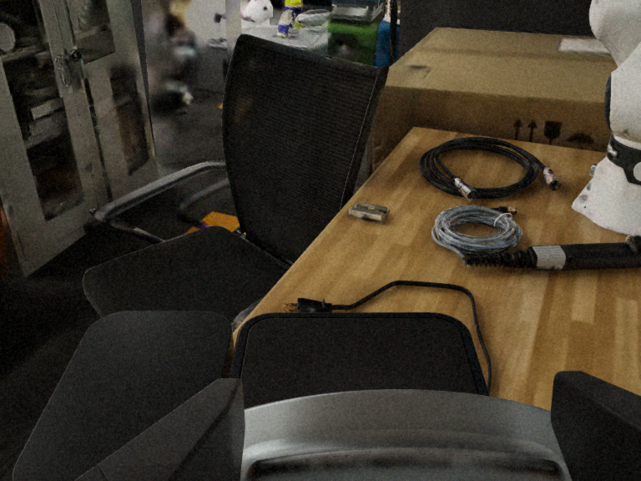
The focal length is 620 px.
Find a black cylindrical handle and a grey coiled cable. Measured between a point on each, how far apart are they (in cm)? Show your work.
Black cylindrical handle: at (609, 252), depth ≈ 91.1 cm
Grey coiled cable: at (481, 219), depth ≈ 103.4 cm
Difference in the image plane ≈ 16.6 cm
Depth difference = 103.4 − 91.1 = 12.3 cm
Total distance = √(difference in the image plane² + depth difference²) = √(16.6² + 12.3²) = 20.7 cm
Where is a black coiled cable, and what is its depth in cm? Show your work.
Position in the image: (454, 185)
Opposite edges: (420, 171), (543, 163)
Size in the image = √((543 − 420)² + (171 − 163)²) = 123 px
Actual size ≈ 24.7 cm
Distance = focal length × actual size / size in the image = 620 × 24.7 / 123 = 124.5 cm
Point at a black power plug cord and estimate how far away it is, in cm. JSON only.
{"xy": [300, 306], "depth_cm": 81.4}
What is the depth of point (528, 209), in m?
1.097
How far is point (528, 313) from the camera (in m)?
0.836
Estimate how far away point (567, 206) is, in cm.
110.3
